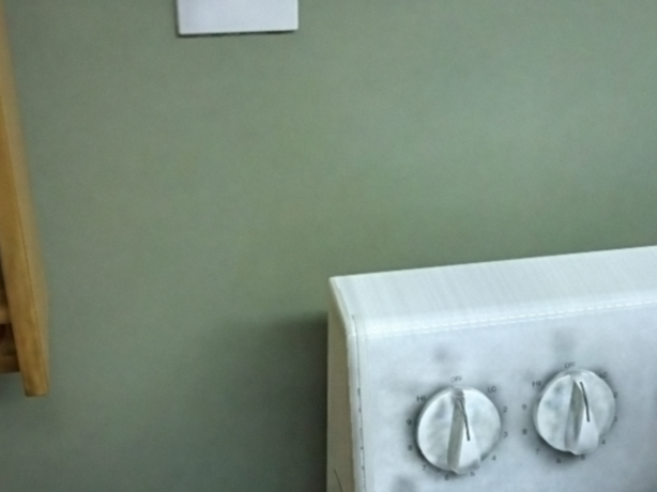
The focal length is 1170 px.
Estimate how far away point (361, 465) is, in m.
0.684
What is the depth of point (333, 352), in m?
0.715
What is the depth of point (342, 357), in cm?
68.4
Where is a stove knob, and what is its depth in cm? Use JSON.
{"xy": [575, 404], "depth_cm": 69.9}
